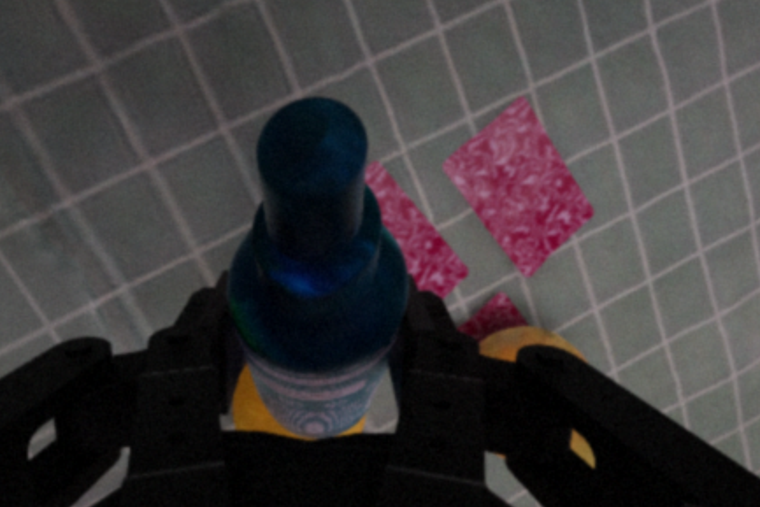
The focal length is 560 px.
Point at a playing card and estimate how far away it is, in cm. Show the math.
Location: (520, 204)
Endpoints: (481, 219), (561, 159)
Size in the image = sqrt((561 - 481)^2 + (219 - 159)^2) = 100 px
Actual size ≈ 5.6 cm
Distance from the camera = focal length * actual size / size in the image = 560 * 5.6 / 100 = 31.4 cm
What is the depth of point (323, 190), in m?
0.08
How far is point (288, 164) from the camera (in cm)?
8.0
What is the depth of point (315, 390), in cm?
13.6
